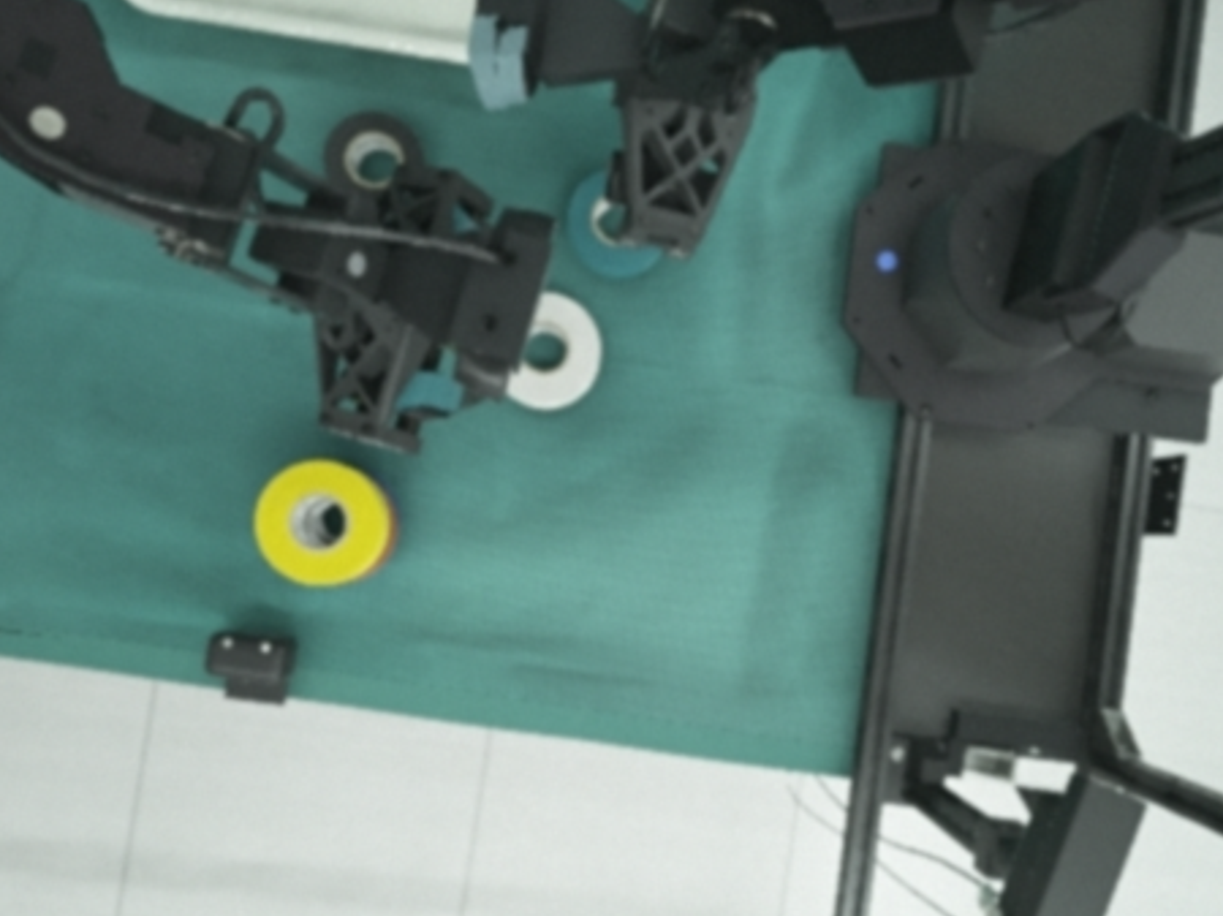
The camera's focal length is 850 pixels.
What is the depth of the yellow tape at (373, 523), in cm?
51.3
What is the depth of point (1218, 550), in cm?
144.4
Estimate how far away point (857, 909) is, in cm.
61.0
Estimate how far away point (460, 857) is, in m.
1.317
